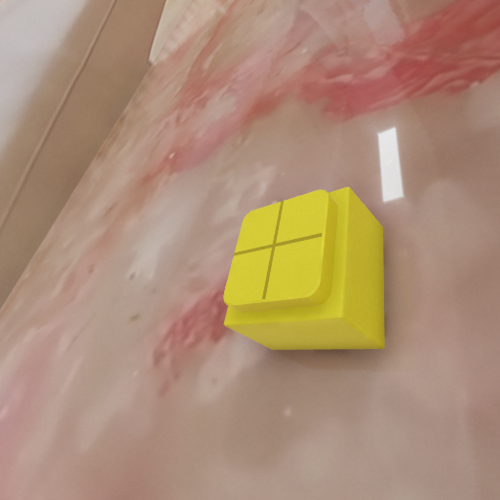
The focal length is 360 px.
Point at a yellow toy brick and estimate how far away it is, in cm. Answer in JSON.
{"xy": [301, 264], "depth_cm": 7.3}
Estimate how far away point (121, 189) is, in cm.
25.3
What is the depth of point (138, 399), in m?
0.117
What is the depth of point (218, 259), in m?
0.133
